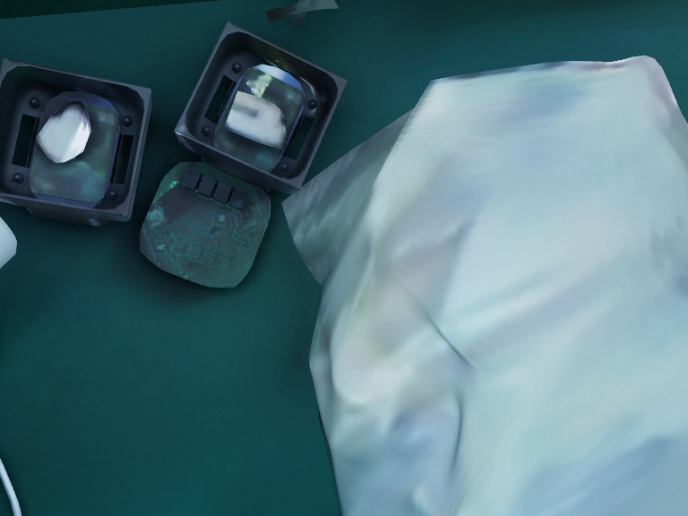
Distance of the spot at pixel column 184, row 407 from the lens? 44.7 cm
Tell me the distance from the viewpoint to the charging cord near column 9, row 491. 41.3 cm
depth from camera for the spot at pixel column 685, row 55 57.2 cm
Is it the case that the spot at pixel column 633, row 18 lies farther from the camera than the spot at pixel column 234, row 232? Yes
